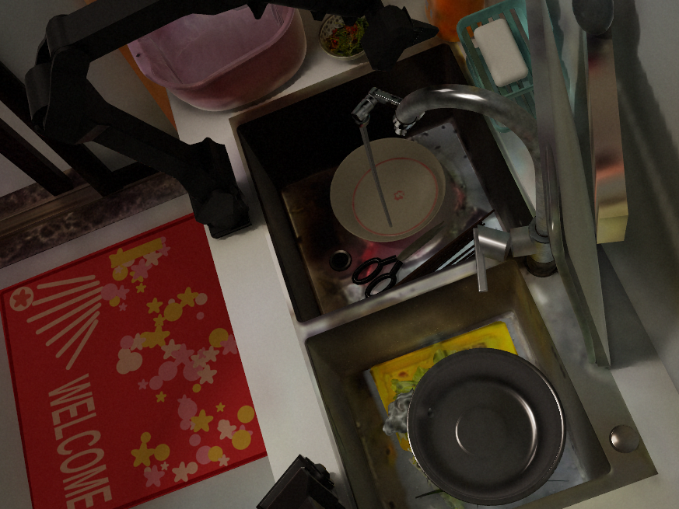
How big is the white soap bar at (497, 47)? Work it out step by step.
True span ≈ 8.2 cm
Edges: (487, 23), (514, 82)
Span in the image = √((514 - 487)² + (82 - 23)²) = 65 px
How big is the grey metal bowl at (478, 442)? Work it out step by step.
True span ≈ 23.3 cm
Edges: (406, 426), (566, 426)
Span in the image = 566 - 406 = 160 px
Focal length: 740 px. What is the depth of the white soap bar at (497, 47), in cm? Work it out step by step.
Depth = focal length × true span / span in the image = 740 × 8.2 / 65 = 93.4 cm
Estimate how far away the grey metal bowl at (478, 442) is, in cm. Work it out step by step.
Depth = focal length × true span / span in the image = 740 × 23.3 / 160 = 107.8 cm
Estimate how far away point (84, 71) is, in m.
0.780
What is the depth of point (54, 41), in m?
0.752
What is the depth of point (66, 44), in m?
0.749
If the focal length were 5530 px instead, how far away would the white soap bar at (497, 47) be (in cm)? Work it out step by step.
Depth = focal length × true span / span in the image = 5530 × 8.2 / 65 = 697.6 cm
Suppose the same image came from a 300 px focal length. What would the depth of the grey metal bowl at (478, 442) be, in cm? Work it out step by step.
Depth = focal length × true span / span in the image = 300 × 23.3 / 160 = 43.7 cm
